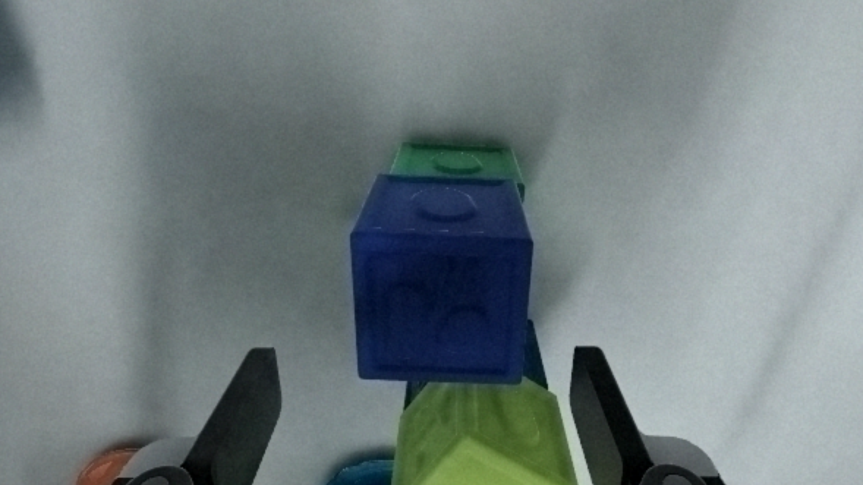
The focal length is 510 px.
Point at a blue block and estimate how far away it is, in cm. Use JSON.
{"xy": [447, 293], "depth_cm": 15.6}
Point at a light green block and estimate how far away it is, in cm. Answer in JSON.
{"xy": [512, 441], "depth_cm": 19.3}
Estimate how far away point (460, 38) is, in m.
0.230
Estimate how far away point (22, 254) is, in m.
0.274
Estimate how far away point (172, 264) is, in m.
0.275
